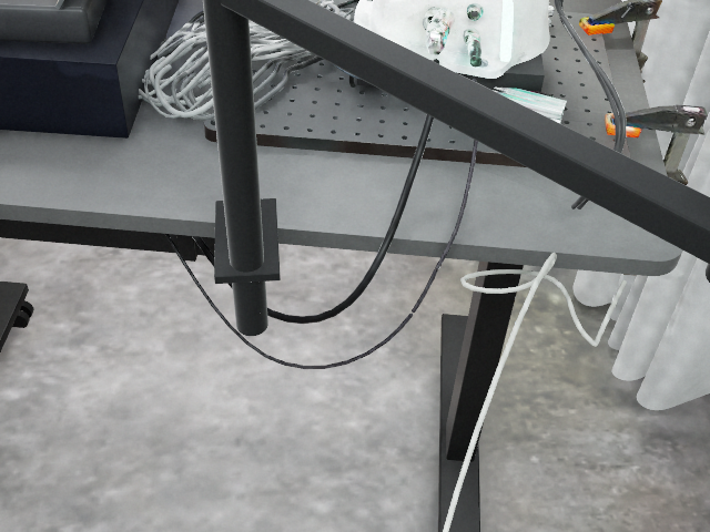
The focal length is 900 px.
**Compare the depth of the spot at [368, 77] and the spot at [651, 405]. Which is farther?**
the spot at [651, 405]

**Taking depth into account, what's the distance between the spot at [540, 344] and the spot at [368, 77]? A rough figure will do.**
about 1.4 metres

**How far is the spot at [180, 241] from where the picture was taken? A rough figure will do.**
about 1.0 metres

